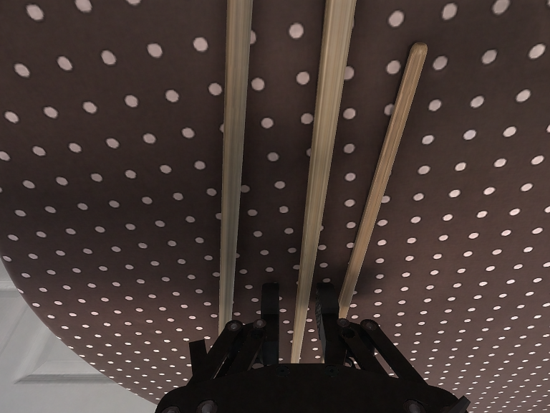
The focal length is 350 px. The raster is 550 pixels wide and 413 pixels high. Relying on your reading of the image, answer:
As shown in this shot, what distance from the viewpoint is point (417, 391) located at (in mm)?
105

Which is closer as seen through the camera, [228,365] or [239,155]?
[239,155]

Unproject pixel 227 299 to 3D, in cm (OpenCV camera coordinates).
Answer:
(-2.2, 4.3, 16.3)

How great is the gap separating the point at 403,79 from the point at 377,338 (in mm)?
92

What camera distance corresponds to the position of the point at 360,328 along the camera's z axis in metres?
0.137

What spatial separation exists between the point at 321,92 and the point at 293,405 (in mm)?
89

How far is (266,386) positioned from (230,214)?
5.7 centimetres

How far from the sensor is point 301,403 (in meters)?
0.102

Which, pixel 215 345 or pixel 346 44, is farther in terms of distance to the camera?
pixel 215 345

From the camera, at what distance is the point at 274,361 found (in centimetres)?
13.7

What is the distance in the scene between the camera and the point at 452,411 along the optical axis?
4.3cm

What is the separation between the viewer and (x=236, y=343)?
136 mm

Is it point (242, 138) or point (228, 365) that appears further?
point (228, 365)

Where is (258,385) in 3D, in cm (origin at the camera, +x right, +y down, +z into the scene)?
(-0.5, 5.5, 10.8)

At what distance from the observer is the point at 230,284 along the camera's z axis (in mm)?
154

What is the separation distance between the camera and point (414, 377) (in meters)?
0.115
